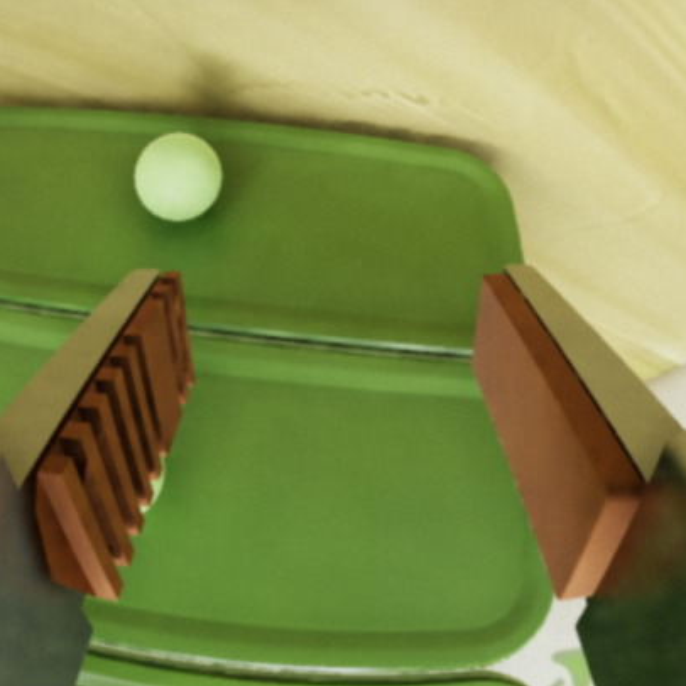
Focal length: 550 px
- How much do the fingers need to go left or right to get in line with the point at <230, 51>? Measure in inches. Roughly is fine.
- Roughly 1in left.
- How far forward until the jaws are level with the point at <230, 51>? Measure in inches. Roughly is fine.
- Approximately 4in.
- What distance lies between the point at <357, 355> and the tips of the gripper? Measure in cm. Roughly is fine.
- About 5cm from the point at <357, 355>.
